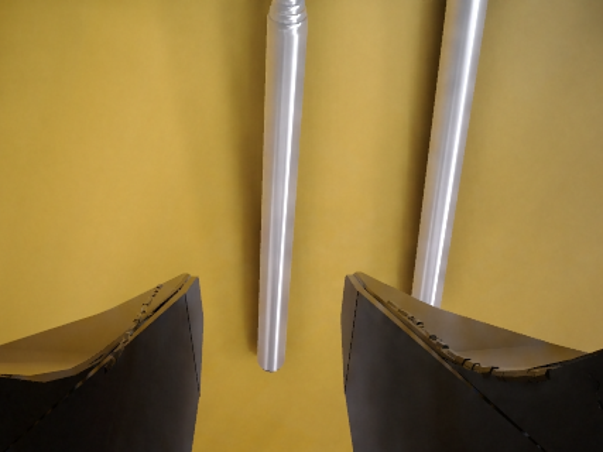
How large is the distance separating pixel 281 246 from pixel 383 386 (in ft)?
0.441

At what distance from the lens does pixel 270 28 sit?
0.177m

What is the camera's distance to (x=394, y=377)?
8.2 cm

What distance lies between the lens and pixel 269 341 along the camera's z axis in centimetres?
25.1

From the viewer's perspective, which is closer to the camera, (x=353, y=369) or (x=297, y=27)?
(x=353, y=369)

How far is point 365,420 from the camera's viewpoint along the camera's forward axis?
0.102m

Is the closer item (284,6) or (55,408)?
(55,408)

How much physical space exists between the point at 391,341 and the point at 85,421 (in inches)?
1.40

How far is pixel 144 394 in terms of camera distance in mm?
80

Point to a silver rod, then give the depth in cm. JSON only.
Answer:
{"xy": [466, 14], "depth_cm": 18.1}

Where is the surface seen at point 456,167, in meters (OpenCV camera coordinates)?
(0.041, -0.016, 0.209)

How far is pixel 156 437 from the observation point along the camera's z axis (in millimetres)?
86

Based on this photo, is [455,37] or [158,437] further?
[455,37]

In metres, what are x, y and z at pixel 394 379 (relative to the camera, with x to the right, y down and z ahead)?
(0.010, 0.016, 0.082)

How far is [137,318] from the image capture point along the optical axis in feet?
0.262

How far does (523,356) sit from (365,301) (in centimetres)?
3.9

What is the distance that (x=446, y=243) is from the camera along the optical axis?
0.744ft
